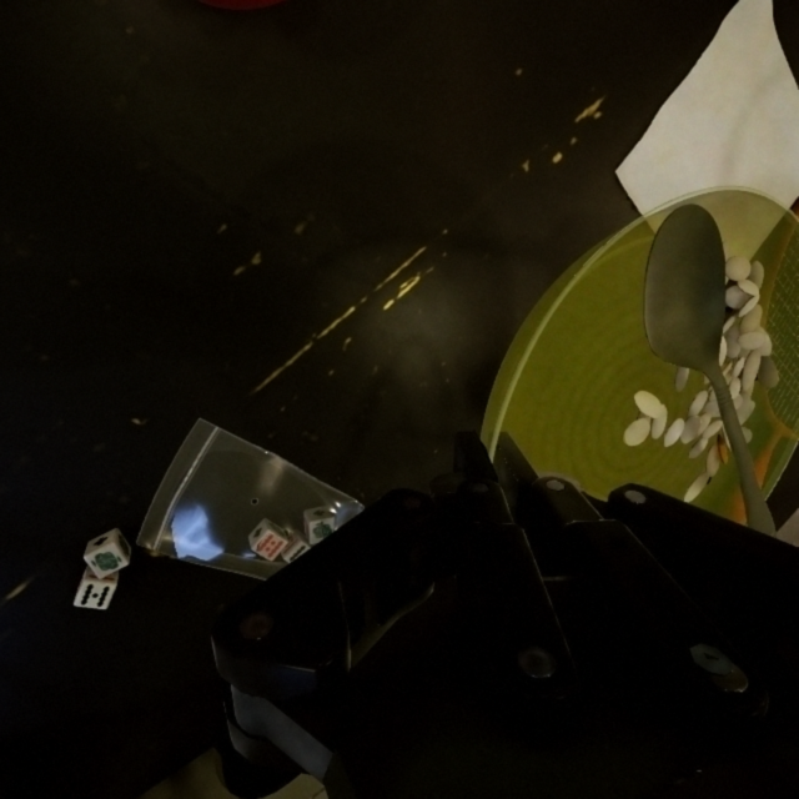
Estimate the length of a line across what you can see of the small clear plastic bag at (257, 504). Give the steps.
Real span: about 7.2 cm
Edge pixels: (226, 570), (280, 457)
Span in the image = sqrt((280 - 226)^2 + (570 - 457)^2) = 125 px
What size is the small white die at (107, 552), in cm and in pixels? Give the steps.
Real span: about 2.1 cm
Edge pixels: (98, 535), (116, 570)
Span in the image = sqrt((116 - 98)^2 + (570 - 535)^2) = 39 px
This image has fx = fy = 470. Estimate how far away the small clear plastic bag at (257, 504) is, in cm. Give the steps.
Depth = focal length * real span / span in the image = 470 * 7.2 / 125 = 27.1 cm
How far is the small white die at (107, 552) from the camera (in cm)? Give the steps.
Depth = focal length * real span / span in the image = 470 * 2.1 / 39 = 25.3 cm
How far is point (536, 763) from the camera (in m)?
0.062
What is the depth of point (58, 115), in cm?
20.2
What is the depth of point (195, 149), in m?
0.225
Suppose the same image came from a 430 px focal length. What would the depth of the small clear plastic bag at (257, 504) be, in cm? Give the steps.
Depth = focal length * real span / span in the image = 430 * 7.2 / 125 = 24.8 cm
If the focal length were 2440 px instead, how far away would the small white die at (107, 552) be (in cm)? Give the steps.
Depth = focal length * real span / span in the image = 2440 * 2.1 / 39 = 131.4 cm
